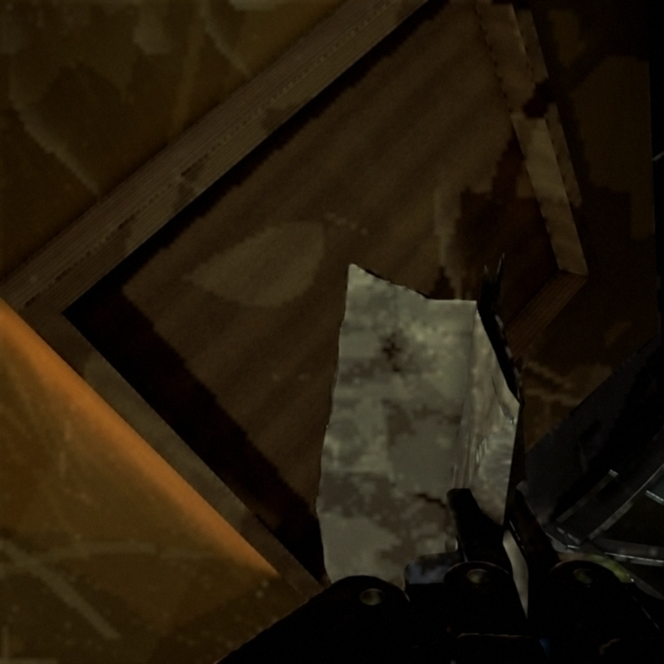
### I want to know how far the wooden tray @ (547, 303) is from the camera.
around 325 mm

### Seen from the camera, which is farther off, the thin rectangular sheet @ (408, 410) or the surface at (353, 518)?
the surface at (353, 518)

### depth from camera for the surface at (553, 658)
around 117 mm

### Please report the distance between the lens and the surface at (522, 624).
around 103 mm

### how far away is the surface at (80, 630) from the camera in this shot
around 243 mm

